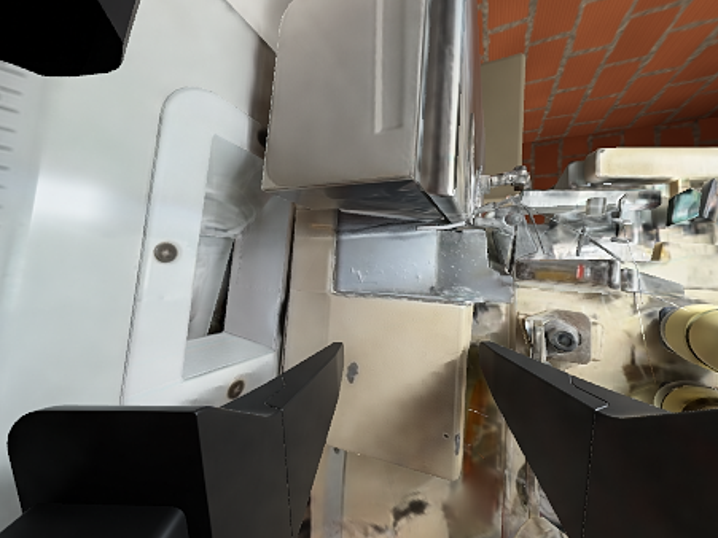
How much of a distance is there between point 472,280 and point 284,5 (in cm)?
17.6

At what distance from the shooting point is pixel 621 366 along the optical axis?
9.3 centimetres

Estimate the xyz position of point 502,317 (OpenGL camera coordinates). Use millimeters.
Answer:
(69, -22, -113)

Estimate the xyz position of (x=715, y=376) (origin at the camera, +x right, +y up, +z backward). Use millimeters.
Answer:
(131, -39, -83)

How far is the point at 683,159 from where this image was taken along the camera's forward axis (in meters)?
0.092

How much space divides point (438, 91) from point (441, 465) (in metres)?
0.143

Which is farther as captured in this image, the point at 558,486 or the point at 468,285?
the point at 468,285

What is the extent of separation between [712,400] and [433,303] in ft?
0.300

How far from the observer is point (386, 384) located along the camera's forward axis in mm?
115

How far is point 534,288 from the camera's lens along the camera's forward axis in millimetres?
104

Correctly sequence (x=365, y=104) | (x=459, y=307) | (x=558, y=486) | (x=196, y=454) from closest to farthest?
1. (x=196, y=454)
2. (x=558, y=486)
3. (x=365, y=104)
4. (x=459, y=307)

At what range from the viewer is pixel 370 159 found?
0.080m

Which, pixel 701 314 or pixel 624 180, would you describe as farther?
pixel 624 180

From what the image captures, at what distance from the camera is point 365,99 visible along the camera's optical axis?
0.082 meters

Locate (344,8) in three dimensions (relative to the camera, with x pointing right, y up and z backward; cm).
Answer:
(-0.5, 10.2, -8.9)

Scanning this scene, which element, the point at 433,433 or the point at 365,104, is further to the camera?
the point at 433,433

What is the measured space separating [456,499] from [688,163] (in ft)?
0.601

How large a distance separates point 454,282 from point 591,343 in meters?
0.056

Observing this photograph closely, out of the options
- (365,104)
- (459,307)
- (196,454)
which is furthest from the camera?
(459,307)

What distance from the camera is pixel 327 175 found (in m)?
0.088

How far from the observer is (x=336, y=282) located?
0.123 metres

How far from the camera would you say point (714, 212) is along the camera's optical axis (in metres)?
0.089

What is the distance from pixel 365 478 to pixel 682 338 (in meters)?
0.152
